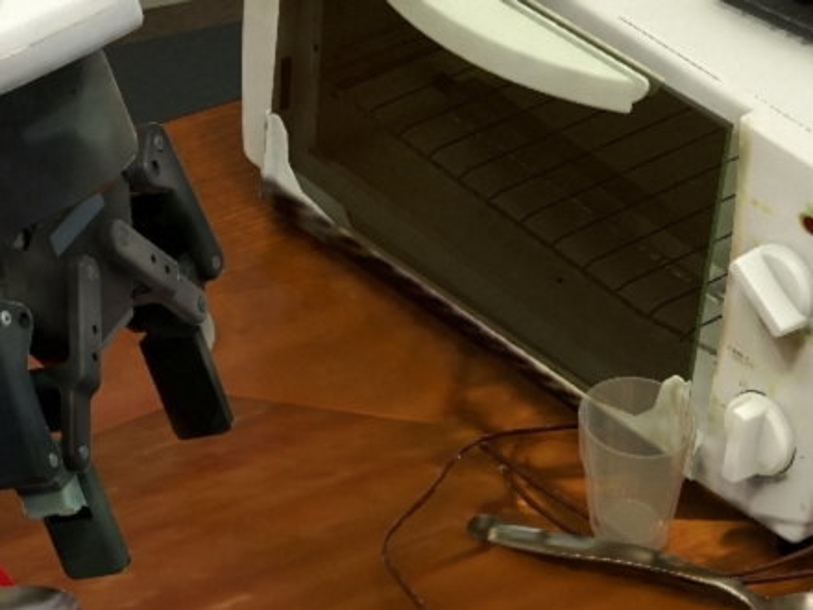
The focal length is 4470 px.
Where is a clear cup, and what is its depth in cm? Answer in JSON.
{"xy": [625, 472], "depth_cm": 186.0}
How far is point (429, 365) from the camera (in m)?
2.00
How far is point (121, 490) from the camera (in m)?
1.91
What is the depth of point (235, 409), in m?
1.96
